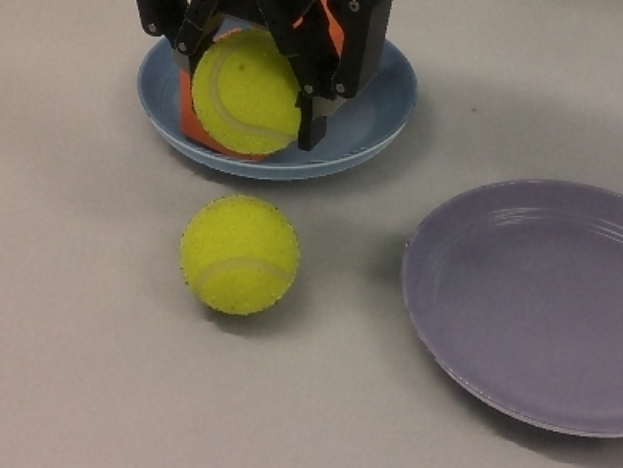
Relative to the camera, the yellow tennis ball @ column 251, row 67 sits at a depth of 50.7 centimeters.
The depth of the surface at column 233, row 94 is 50.8 centimeters.
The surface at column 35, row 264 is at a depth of 61.3 centimeters.
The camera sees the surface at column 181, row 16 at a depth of 53.7 centimeters.
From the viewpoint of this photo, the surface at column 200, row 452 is 51.8 centimeters away.
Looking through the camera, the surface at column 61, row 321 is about 58.0 centimeters away.
